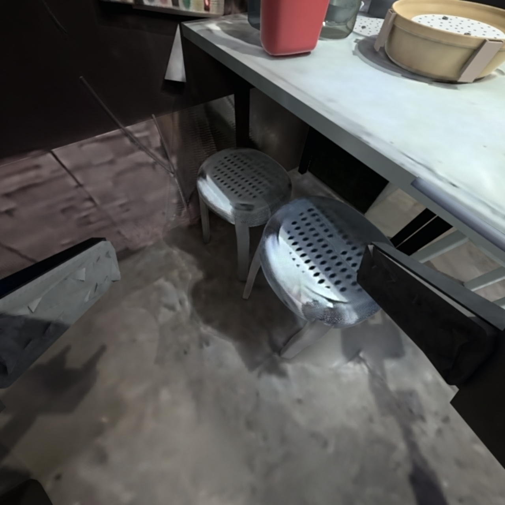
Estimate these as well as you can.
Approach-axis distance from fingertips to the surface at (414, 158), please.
About 23.6 cm
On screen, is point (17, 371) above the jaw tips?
No
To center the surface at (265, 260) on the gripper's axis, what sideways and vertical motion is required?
4.1 cm right; 17.3 cm down
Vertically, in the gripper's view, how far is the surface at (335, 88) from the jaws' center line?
14.7 cm up
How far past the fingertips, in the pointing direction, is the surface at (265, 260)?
About 33.2 cm
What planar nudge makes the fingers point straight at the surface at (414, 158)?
23.1 cm right; 3.2 cm up
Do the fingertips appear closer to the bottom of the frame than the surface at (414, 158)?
Yes
